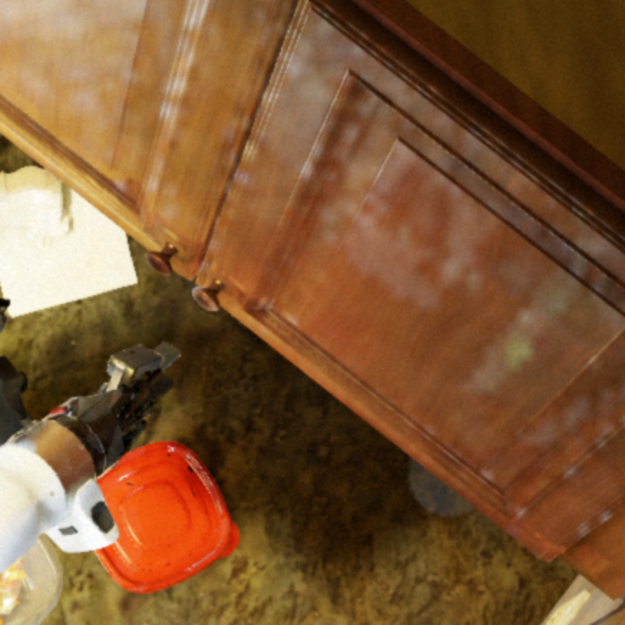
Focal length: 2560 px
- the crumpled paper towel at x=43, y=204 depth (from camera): 2.97 m.
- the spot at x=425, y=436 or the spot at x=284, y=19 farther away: The spot at x=425, y=436.
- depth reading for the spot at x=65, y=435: 2.33 m.
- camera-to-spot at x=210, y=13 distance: 1.89 m.
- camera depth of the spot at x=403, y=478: 2.98 m.
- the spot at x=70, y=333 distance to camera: 2.97 m.
